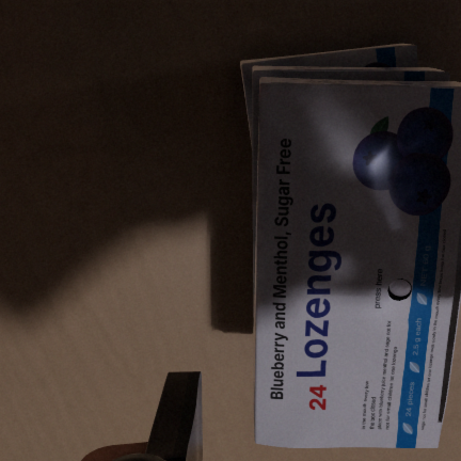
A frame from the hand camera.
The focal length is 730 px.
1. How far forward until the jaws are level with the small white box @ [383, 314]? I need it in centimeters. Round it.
6 centimeters
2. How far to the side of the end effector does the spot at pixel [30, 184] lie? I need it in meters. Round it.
0.13 meters to the left
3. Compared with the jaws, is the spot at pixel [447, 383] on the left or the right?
right
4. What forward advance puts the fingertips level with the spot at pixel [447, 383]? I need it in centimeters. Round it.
7 centimeters
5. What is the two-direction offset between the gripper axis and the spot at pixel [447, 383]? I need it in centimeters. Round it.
3 centimeters to the right, 3 centimeters down
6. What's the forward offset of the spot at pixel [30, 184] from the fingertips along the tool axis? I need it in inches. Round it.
6 inches
